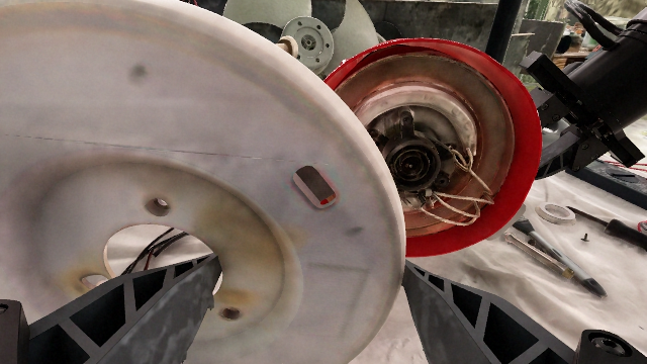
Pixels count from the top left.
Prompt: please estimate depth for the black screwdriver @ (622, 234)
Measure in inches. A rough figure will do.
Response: 15

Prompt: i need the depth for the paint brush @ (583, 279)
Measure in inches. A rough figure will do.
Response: 13

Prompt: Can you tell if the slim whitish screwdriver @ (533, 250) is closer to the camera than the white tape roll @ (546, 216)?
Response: Yes.

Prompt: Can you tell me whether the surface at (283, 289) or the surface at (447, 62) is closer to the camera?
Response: surface at (283, 289)

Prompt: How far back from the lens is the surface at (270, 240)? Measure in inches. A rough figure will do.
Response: 4

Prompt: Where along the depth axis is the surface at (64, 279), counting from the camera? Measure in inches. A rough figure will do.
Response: 5

